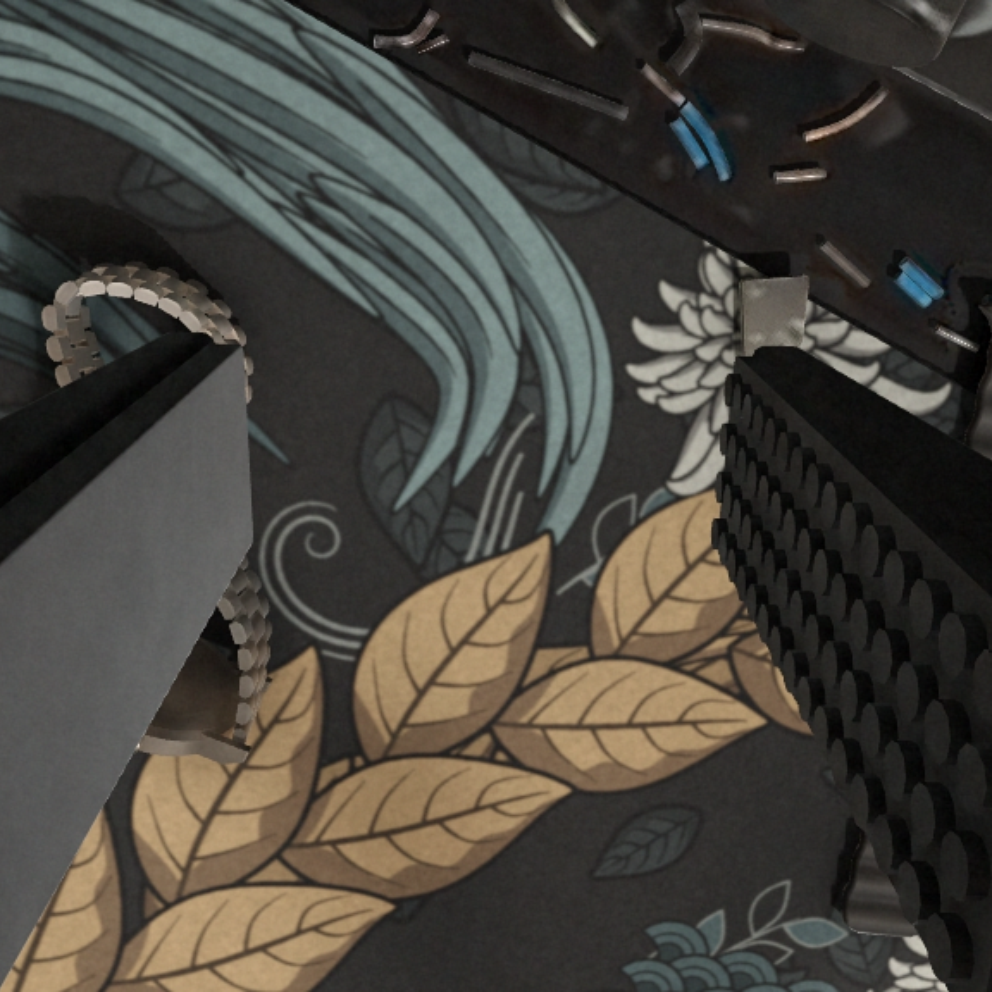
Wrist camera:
Verify: TCP axis passes within 20 mm of pixel (467, 536). Return a boolean.
False
How far to go forward till I'm level with the long thin cylinder at (517, 74)?
95 mm.
How far forward must the end effector still travel before its fingertips come level with pixel (467, 536)?
87 mm.
Determine whether pixel (374, 717) is within 50 mm of the end-effector fingertips. Return a boolean.
False
Along the gripper's own up/down axis, how far is the long thin cylinder at (517, 74) from the gripper's pointing line?
38 mm up.
